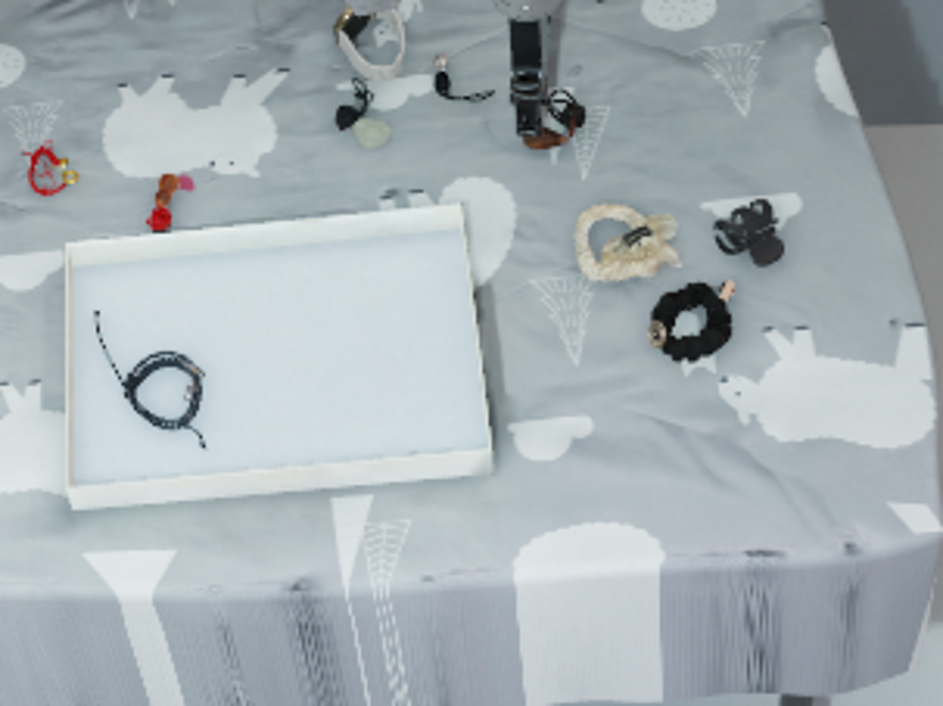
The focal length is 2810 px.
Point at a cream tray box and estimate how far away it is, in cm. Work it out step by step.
Position in the image: (303, 393)
Edges: (66, 375), (479, 338)
Size in the image = √((479 − 66)² + (375 − 338)²) = 415 px
Real size ≈ 33.8 cm
Distance from the camera = focal length × real size / size in the image = 2810 × 33.8 / 415 = 228.9 cm
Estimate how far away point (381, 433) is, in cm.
222.9
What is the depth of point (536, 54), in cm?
226.6
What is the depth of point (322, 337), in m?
2.30
